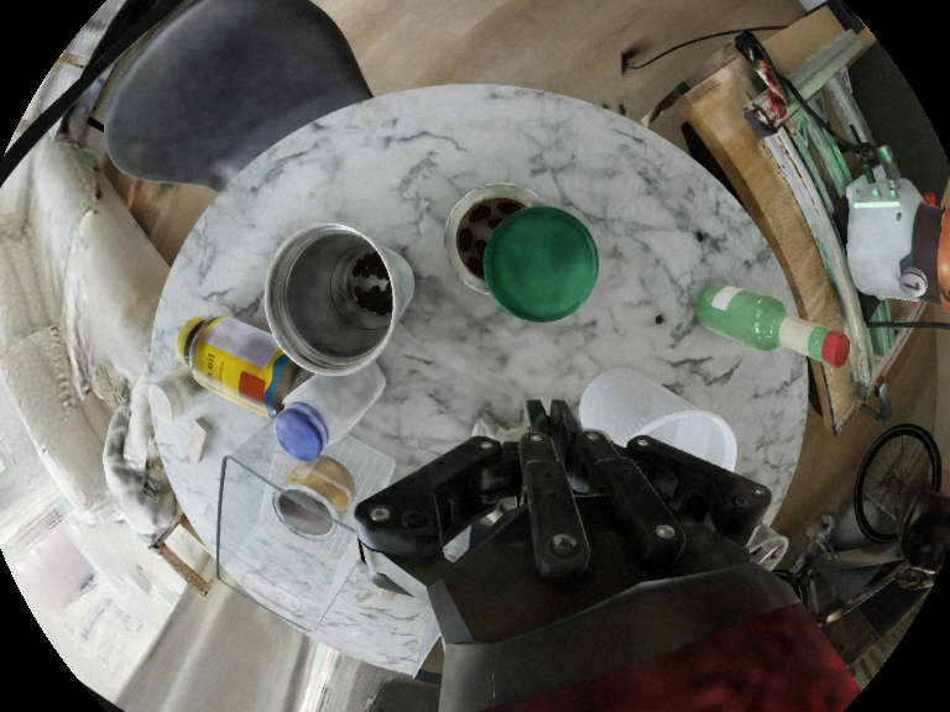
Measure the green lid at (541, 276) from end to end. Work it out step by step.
Actual size: about 8.5 cm
Edges: (541, 206), (541, 322)
Apparent size = 322 - 206 = 116 px
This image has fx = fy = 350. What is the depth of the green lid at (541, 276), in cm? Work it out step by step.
Distance from the camera = focal length * actual size / apparent size = 350 * 8.5 / 116 = 25.6 cm
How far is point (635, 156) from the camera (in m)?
0.275
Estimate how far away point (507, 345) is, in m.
0.334
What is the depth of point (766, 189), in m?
0.291
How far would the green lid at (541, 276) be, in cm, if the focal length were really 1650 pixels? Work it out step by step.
Distance from the camera = focal length * actual size / apparent size = 1650 * 8.5 / 116 = 120.9 cm
